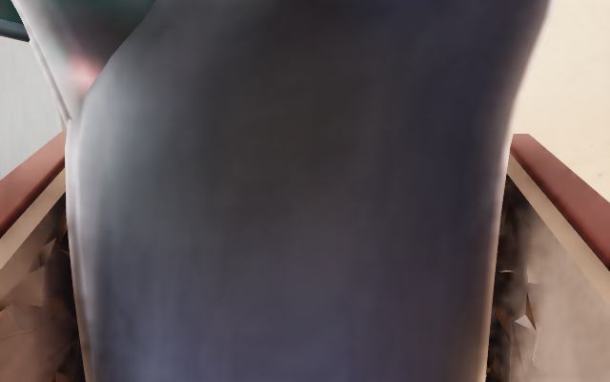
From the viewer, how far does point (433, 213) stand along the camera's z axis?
0.04 metres

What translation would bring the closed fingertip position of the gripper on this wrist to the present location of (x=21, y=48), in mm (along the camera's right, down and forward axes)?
(-234, -123, 436)

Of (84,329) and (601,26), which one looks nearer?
(84,329)

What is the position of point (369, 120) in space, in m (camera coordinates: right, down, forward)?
(0.004, -0.005, 0.040)

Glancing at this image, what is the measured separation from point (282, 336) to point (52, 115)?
465mm

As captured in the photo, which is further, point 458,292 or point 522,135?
point 522,135

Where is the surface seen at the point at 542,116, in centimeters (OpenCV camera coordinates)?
(11.7, -3.6, 30.1)

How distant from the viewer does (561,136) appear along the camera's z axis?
29.5 centimetres

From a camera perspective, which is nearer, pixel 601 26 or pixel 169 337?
pixel 169 337

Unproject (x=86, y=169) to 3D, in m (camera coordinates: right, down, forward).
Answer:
(-0.016, -0.002, 0.043)

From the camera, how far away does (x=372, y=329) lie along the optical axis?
0.148 ft

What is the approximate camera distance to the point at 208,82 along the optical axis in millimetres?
39

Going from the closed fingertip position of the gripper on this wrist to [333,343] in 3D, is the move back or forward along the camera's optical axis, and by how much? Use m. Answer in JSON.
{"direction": "back", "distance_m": 0.026}

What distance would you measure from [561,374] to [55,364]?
41 millimetres

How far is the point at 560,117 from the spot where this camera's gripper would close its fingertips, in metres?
0.26

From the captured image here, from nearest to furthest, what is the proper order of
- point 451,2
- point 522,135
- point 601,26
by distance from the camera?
point 451,2 → point 522,135 → point 601,26

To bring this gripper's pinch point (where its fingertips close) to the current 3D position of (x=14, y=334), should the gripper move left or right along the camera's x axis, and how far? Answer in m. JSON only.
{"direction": "left", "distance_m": 0.020}

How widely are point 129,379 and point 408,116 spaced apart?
0.095 feet

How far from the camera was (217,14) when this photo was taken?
0.04 m

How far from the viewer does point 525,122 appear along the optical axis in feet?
0.99

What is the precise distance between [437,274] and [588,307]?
1.0cm

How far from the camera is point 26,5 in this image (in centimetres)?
4.2

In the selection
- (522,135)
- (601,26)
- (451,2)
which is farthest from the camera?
(601,26)

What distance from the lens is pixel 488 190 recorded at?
45 millimetres

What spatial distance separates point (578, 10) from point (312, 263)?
322 mm

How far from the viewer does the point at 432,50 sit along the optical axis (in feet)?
0.13
